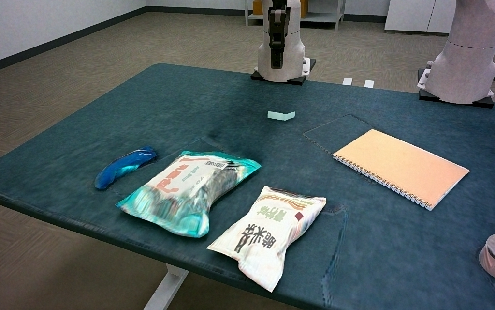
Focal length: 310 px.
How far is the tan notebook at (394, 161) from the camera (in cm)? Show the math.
Real span ~ 20.9 cm
Edges: (354, 140), (450, 190)
Span in the image = sqrt((450 - 354)**2 + (190 - 140)**2) = 108 px
Depth = focal length * real span / span in the image = 310 * 20.9 / 108 = 60.0 cm
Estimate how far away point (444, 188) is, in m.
0.575
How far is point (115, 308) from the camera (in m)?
1.200
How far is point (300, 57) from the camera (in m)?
0.967
